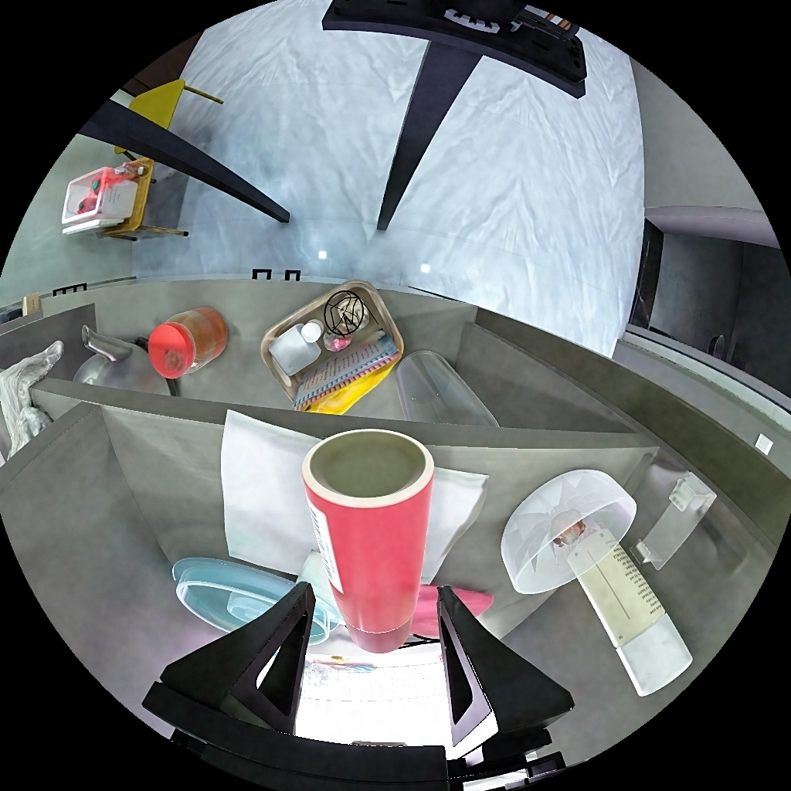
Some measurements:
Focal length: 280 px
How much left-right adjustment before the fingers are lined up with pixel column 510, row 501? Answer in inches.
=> right 2.4 inches
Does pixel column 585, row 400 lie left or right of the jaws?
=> right
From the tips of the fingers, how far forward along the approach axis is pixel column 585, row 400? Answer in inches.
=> approximately 4.3 inches
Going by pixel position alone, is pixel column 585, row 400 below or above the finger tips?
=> above
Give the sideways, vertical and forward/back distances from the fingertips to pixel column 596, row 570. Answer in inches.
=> right 4.9 inches, down 0.7 inches and forward 0.3 inches
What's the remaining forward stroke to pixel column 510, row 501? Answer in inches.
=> approximately 0.8 inches
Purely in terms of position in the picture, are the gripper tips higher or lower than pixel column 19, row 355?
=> lower
